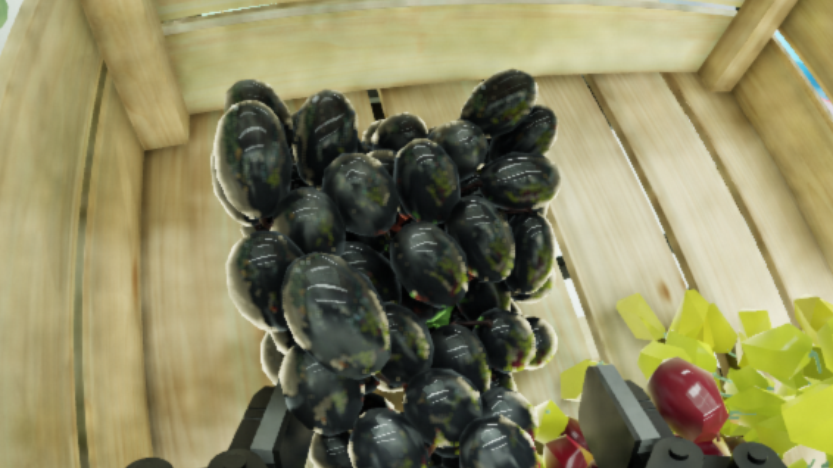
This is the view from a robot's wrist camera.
Is the point at [186, 249] left or right of the robot hand?
[1] right
[2] left
[2]
For alignment with the point at [197, 293], would you move the gripper left or right?
[1] right
[2] left
[2]
Forward gap along the gripper's pointing direction between gripper tips and the point at [186, 249]?
[1] 10.0 cm
[2] 5.0 cm
[3] 40.4 cm
[4] 20.1 cm
[1]
